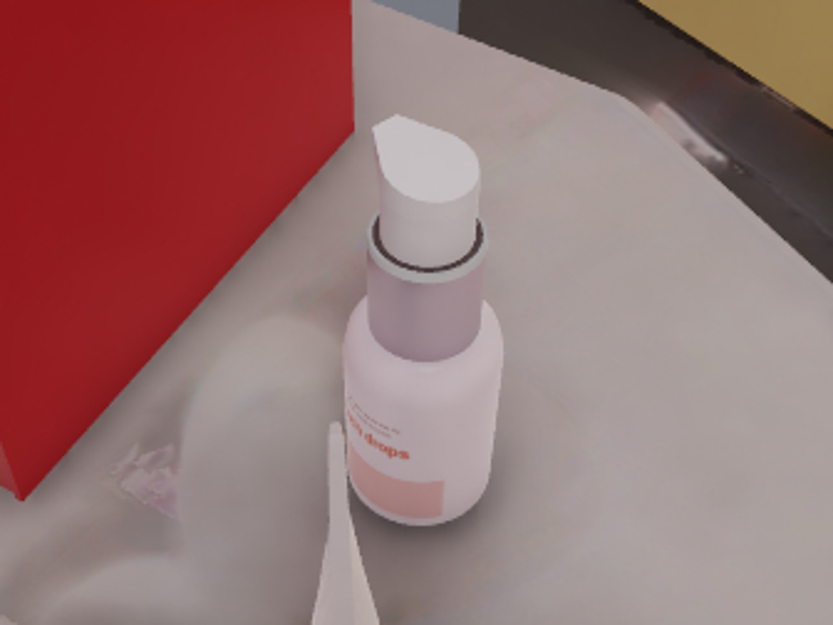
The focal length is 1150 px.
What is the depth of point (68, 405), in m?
0.30
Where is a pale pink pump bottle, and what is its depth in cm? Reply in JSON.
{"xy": [395, 358], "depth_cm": 25.3}
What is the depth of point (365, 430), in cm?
27.1
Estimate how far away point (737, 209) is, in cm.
37.2
